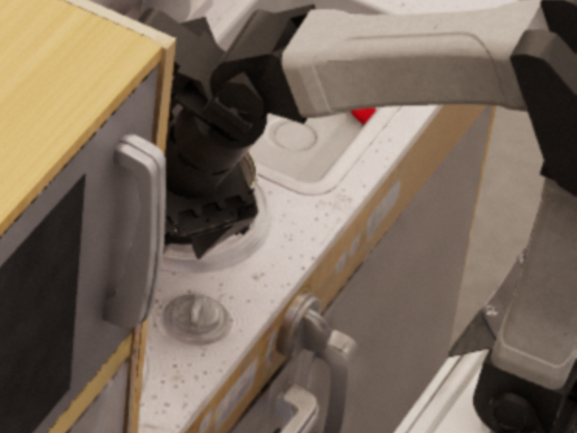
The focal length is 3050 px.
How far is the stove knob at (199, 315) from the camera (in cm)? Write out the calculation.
Real size ≈ 3.8 cm
Edge pixels: (172, 315), (219, 315)
Apparent size = 219 - 172 = 47 px
Depth = focal length × real size / apparent size = 3050 × 3.8 / 47 = 246.6 cm
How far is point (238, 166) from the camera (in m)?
2.320
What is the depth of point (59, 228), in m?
1.953
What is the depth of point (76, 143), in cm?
192.0
